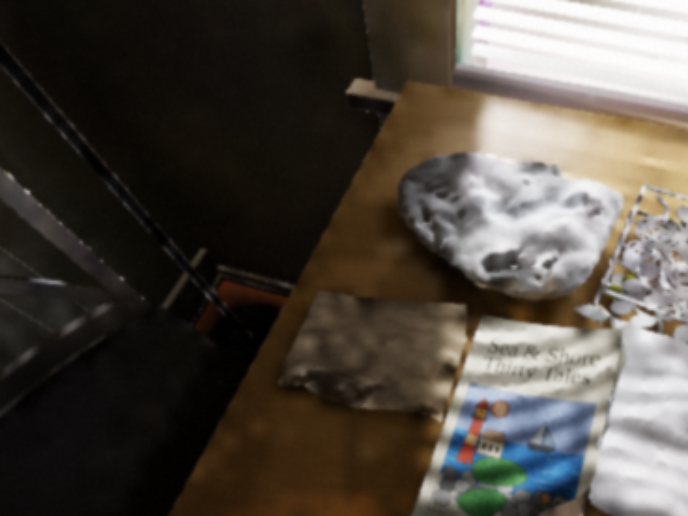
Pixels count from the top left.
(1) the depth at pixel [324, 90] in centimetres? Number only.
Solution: 80.0
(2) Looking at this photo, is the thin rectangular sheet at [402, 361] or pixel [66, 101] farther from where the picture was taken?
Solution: pixel [66, 101]
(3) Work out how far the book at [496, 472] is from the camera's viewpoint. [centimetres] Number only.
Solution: 28.2
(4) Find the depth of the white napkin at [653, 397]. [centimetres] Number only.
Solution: 30.6
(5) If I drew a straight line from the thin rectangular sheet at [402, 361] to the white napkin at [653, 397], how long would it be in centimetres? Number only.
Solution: 22.6
